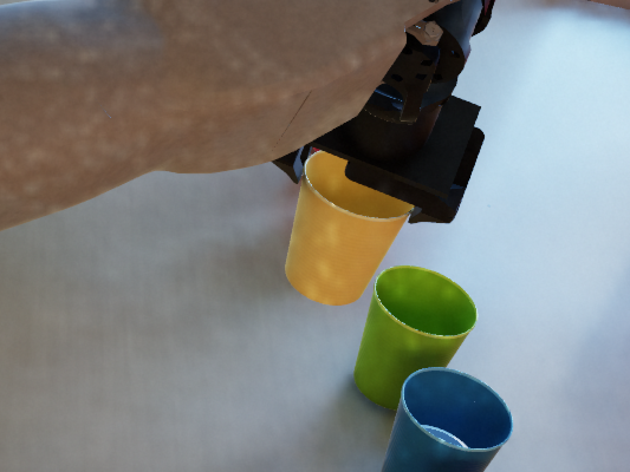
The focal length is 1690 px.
camera depth of the blue plastic cup at pixel (437, 411): 1.13 m.
the green plastic cup at pixel (404, 308) camera depth: 1.21 m.
the surface at (328, 297)–the green plastic cup at pixel (404, 308) distance: 0.13 m.
nearer of the surface at (433, 155) and the surface at (621, 410): The surface at (433, 155).
distance camera to the surface at (411, 395): 1.11 m.
the surface at (328, 297) distance from lens: 1.09 m.
true distance the blue plastic cup at pixel (437, 411) to the surface at (621, 410): 0.21 m.
the surface at (222, 405) z distance from camera: 1.14 m.
